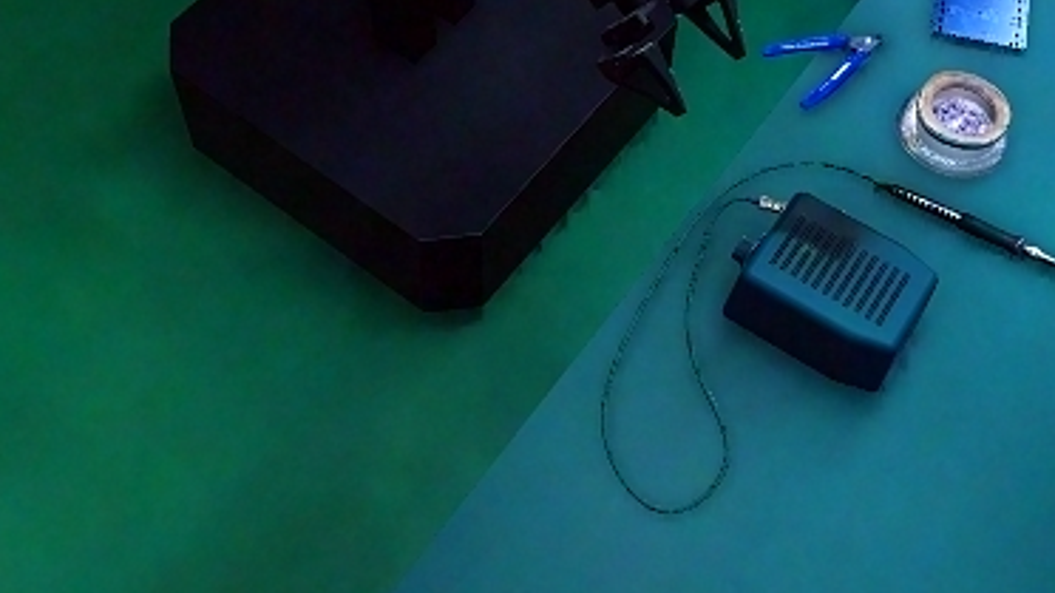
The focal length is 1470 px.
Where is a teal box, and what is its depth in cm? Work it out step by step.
Location: (823, 262)
Edges: (738, 241), (910, 335)
Apparent size = sqrt((910 - 738)^2 + (335 - 241)^2) = 196 px
Physical size: about 18.3 cm
Depth = focal length * physical size / apparent size = 1470 * 18.3 / 196 = 137.2 cm
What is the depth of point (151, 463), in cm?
209.7
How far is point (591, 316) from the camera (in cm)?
224.6
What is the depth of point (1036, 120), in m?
1.589
